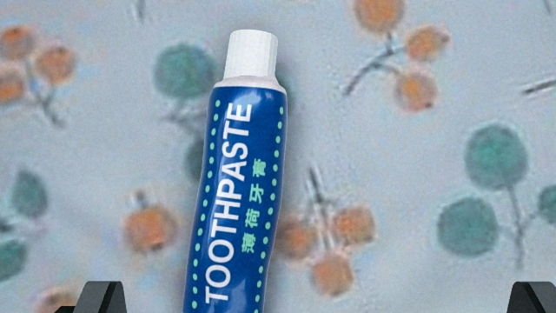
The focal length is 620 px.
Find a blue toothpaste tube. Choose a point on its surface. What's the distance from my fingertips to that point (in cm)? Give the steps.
Where the fingertips would meet: pixel (315, 294), depth: about 14.3 cm
Blue toothpaste tube: pixel (247, 227), depth: about 27.4 cm
Ahead = object depth - fingertip depth = 27.4 - 14.3 = 13.1 cm
Right of the fingertips: about -2.2 cm
Down from the fingertips: about -0.1 cm
Straight-line distance = sqrt(ahead^2 + right^2 + down^2) = sqrt(13.1^2 + (-2.2)^2 + (-0.1)^2) = 13.3 cm
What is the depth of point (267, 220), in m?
0.279
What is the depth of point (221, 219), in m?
0.273
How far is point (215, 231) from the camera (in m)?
0.273
